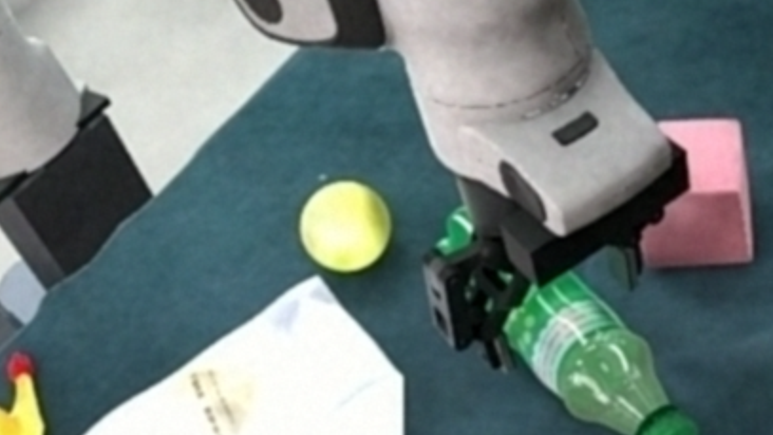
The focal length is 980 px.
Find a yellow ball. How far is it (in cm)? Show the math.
Position in the image: (339, 232)
Edges: (301, 226), (388, 226)
Apparent span = 388 − 301 = 87 px
Real span ≈ 6.4 cm
Depth = focal length × real span / apparent span = 980 × 6.4 / 87 = 72.1 cm
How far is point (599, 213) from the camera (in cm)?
40.7
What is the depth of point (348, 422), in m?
0.525
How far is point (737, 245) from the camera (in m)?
0.609
